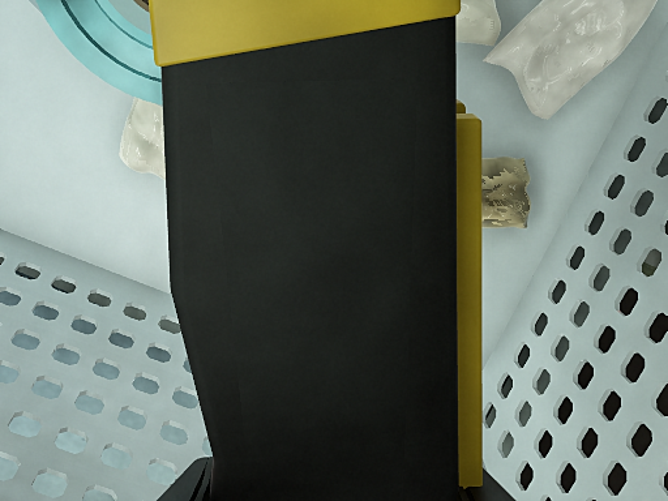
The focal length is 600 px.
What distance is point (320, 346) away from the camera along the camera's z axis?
69 mm

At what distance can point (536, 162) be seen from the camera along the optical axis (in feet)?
0.792

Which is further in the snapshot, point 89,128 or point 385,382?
point 89,128

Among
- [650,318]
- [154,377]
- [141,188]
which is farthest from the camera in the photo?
[141,188]

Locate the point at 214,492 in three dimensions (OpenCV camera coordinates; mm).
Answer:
(-16, 32, 79)

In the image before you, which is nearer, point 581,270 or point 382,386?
point 382,386

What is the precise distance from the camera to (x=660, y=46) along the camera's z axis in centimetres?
22.6

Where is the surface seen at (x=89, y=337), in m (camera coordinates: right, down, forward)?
(-0.095, 0.034, 0.232)

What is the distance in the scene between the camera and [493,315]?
0.851 feet

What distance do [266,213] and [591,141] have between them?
0.696ft

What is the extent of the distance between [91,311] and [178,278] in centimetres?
19.5

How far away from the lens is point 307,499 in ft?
0.258

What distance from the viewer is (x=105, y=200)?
0.824 ft

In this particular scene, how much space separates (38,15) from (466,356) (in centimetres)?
23.2

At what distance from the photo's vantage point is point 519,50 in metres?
0.218

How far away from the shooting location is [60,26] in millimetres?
183

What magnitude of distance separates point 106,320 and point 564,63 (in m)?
0.201
